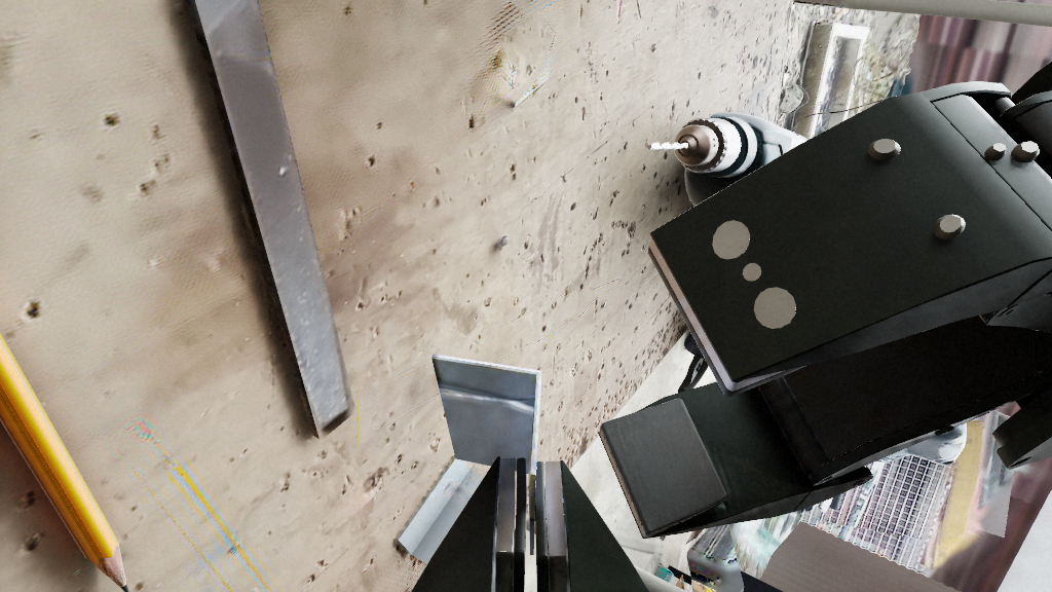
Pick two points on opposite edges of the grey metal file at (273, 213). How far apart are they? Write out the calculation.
Actual size ≈ 1.7 cm
Edges: (249, 221), (307, 204)
Apparent size = sqrt((307 - 249)^2 + (221 - 204)^2) = 60 px
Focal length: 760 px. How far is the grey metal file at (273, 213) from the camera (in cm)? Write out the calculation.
Depth = focal length * actual size / apparent size = 760 * 1.7 / 60 = 21.5 cm
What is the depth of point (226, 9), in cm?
18.1
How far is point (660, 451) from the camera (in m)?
0.175
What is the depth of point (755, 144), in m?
0.410
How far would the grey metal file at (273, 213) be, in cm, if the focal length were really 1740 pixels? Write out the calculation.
Depth = focal length * actual size / apparent size = 1740 * 1.7 / 60 = 49.3 cm
